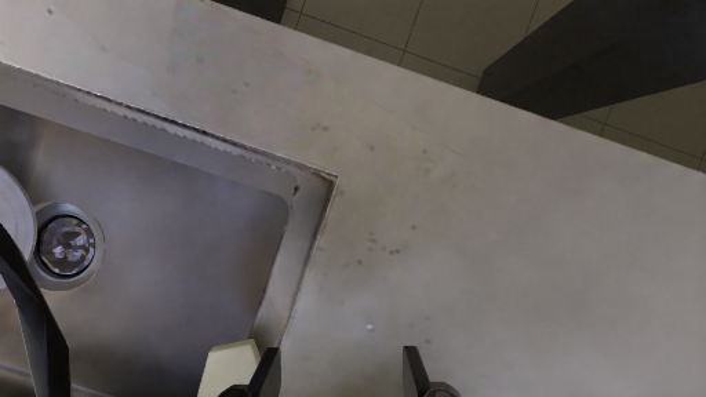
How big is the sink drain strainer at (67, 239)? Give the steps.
Physical size ≈ 7.2 cm
Edges: (67, 216), (67, 274)
Apparent size = 274 - 216 = 58 px
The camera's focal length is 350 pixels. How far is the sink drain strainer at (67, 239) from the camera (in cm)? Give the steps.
Distance from the camera = focal length · physical size / apparent size = 350 · 7.2 / 58 = 43.4 cm
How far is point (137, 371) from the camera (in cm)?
44.2
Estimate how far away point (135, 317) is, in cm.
43.7
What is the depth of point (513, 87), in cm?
70.7
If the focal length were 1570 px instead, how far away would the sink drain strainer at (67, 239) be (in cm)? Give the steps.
Distance from the camera = focal length · physical size / apparent size = 1570 · 7.2 / 58 = 194.9 cm
